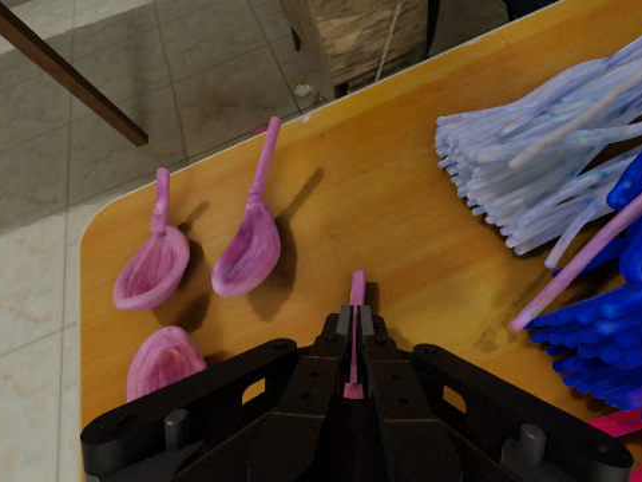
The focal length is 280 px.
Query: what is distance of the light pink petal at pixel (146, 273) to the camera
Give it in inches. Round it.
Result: 8
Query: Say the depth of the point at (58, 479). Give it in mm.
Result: 659
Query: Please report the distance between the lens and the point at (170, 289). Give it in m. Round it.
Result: 0.19
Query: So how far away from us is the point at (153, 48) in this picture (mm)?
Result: 1246
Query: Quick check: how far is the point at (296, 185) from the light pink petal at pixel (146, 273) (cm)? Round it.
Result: 12
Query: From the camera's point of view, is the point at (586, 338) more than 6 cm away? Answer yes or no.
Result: Yes
